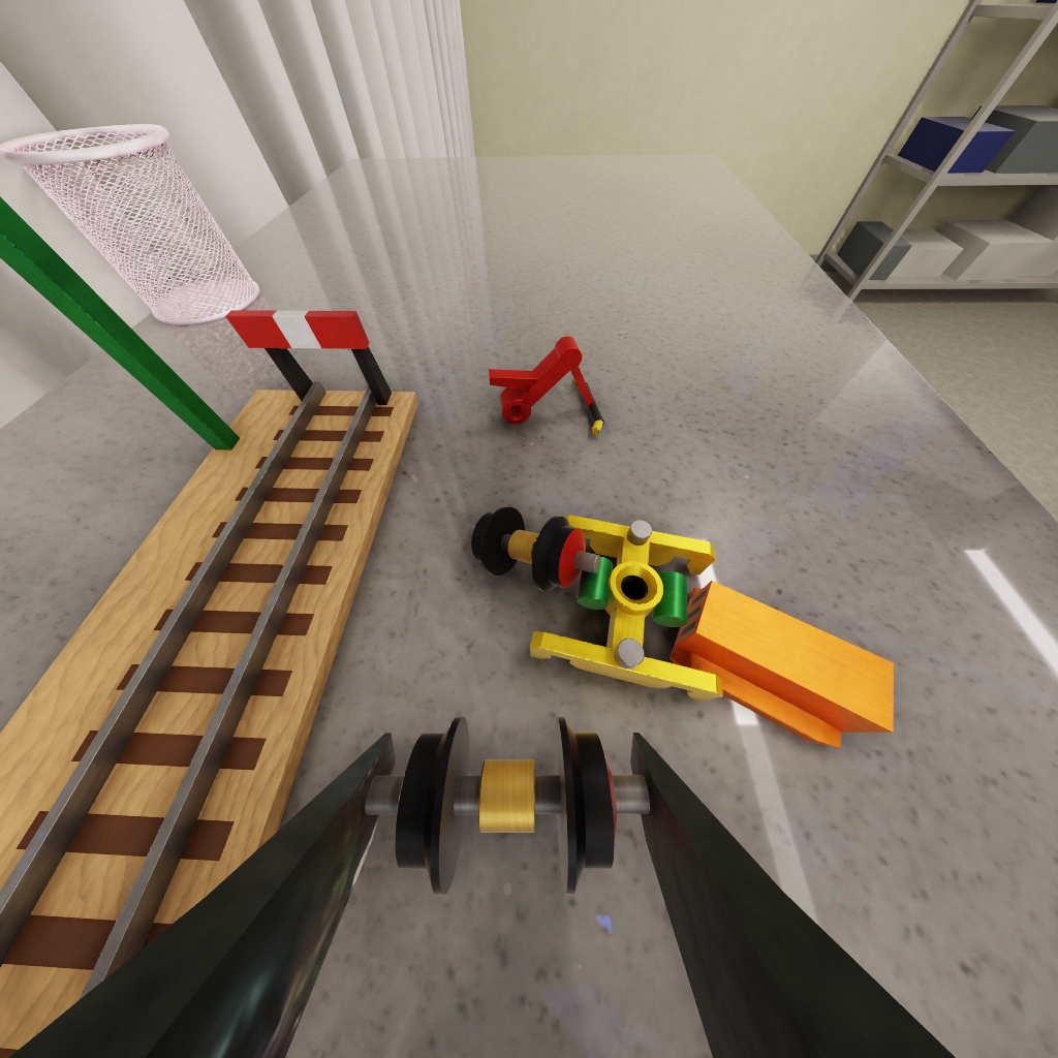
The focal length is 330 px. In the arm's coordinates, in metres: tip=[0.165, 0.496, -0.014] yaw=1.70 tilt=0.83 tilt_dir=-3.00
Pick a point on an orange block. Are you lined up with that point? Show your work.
Orange block: at (744, 653)
Spot straight below the gripper: (517, 749)
Error right in the picture ~ 0.078 m
Error up in the picture ~ 0.027 m
Picture right, in the arm's axes = (cos(yaw), sin(yaw)) = (cos(1.70), sin(1.70)) = (-0.129, 0.992)
Picture up, in the arm's axes = (-sin(yaw), cos(yaw)) = (-0.992, -0.129)
Move = error right * picture right + error up * picture up = 0.078 * (-0.129, 0.992) + 0.027 * (-0.992, -0.129) = (-0.037, 0.074) m
Target = tip + move = (0.165, 0.496) + (-0.037, 0.074) = (0.128, 0.570) m
Distance to move = sqrt((-0.037)**2 + 0.074**2) = 0.083 m
Lined up (within 0.02 m)? 0.083 >= 0.02, so no
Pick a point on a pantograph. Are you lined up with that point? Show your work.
Pantograph: at (554, 368)
Spot straight below the gripper: (517, 749)
Error right in the picture ~ 0.019 m
Error up in the picture ~ 0.176 m
Picture right, in the arm's axes = (cos(yaw), sin(yaw)) = (cos(1.70), sin(1.70)) = (-0.129, 0.992)
Picture up, in the arm's axes = (-sin(yaw), cos(yaw)) = (-0.992, -0.129)
Move = error right * picture right + error up * picture up = 0.019 * (-0.129, 0.992) + 0.176 * (-0.992, -0.129) = (-0.177, -0.004) m
Target = tip + move = (0.165, 0.496) + (-0.177, -0.004) = (-0.012, 0.492) m
Distance to move = sqrt((-0.177)**2 + (-0.004)**2) = 0.177 m
Lined up (within 0.02 m)? 0.177 >= 0.02, so no
